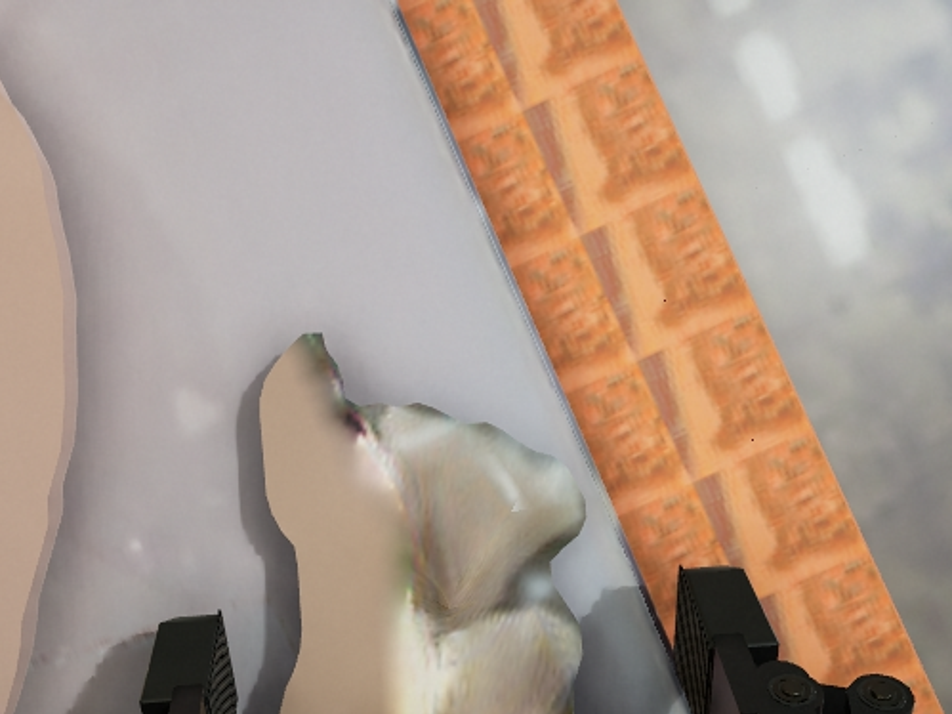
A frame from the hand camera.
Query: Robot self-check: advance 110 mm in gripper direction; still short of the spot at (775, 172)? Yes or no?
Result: No
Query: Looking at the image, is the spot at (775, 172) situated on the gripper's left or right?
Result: Right
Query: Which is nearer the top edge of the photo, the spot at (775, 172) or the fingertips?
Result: The spot at (775, 172)
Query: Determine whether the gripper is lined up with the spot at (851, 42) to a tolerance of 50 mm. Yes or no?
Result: No
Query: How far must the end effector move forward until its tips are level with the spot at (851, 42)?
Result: Approximately 54 mm
